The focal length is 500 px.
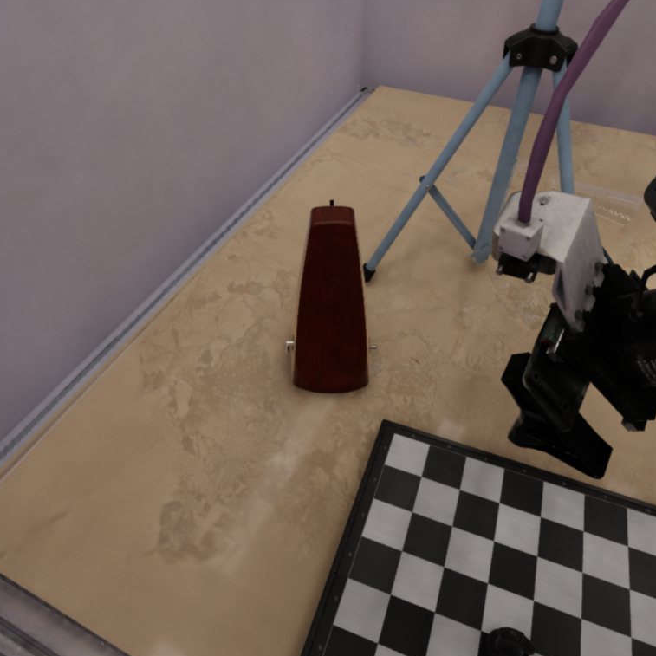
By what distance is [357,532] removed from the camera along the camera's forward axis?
425mm

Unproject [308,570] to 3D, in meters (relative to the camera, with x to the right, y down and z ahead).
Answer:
(-0.016, 0.208, 0.425)

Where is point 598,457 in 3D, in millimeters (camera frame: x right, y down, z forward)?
(171, 82, 315)

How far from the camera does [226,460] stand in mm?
495

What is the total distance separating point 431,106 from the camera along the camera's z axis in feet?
3.423

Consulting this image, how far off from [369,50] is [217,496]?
1.025 meters

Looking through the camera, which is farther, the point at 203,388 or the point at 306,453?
the point at 203,388

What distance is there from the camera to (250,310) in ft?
2.087

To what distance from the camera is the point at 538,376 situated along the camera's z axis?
0.287 m

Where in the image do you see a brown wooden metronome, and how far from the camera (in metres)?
[327, 250], 0.445 metres

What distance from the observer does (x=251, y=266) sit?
2.279 feet

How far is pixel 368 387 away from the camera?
0.555 meters

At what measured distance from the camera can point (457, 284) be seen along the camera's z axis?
67.1cm

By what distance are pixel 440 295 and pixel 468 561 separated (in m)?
0.342

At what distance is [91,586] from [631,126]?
3.825 ft

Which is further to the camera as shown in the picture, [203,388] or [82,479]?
[203,388]

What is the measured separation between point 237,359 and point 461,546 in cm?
31.0

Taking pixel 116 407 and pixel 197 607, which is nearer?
pixel 197 607

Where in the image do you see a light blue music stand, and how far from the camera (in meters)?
(543,37), 0.464 meters
